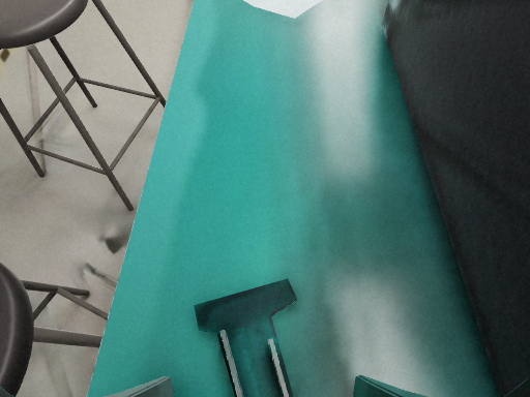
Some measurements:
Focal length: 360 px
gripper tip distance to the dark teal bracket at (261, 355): 1.5 cm
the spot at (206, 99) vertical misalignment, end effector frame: 9.5 cm up
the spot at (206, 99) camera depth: 24.0 cm
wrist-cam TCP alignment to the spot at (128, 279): 6.7 cm left, 2.0 cm up
